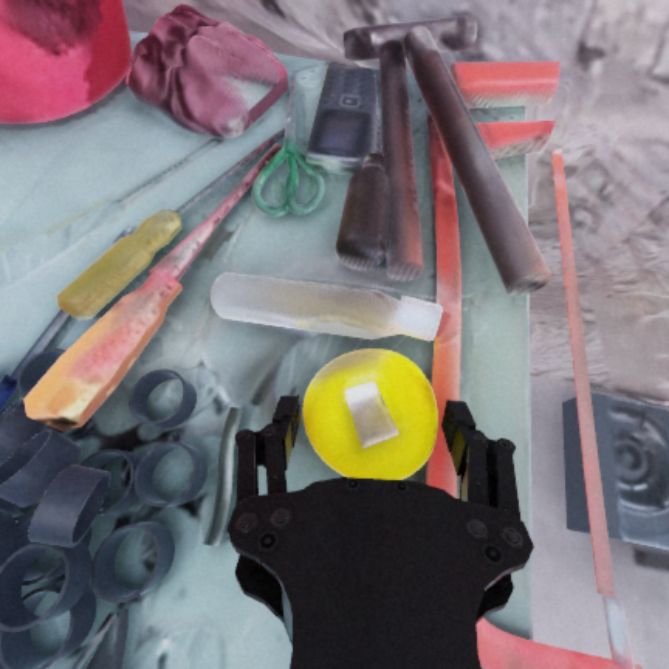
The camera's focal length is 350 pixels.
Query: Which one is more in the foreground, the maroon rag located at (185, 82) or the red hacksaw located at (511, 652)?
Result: red hacksaw
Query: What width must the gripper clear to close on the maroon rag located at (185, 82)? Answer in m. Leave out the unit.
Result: 0.114
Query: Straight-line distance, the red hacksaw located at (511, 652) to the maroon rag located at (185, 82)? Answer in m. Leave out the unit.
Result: 0.406
